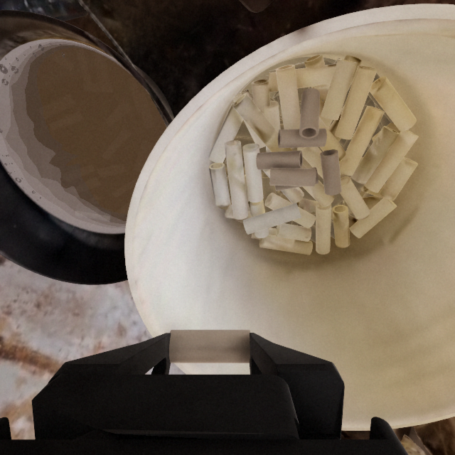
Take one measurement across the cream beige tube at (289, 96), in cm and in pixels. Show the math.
Real span ~ 1.7 cm
Endpoints: (279, 98), (298, 96)
Span in pixels = sqrt((298 - 279)**2 + (98 - 96)**2) = 19 px
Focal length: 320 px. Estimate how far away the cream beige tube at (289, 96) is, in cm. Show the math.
Depth = focal length * real span / span in pixels = 320 * 1.7 / 19 = 28.6 cm
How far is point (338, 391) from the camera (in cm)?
9.8
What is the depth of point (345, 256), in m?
0.390
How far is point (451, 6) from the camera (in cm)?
11.4
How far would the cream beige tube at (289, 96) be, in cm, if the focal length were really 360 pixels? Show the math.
Depth = focal length * real span / span in pixels = 360 * 1.7 / 19 = 32.2 cm
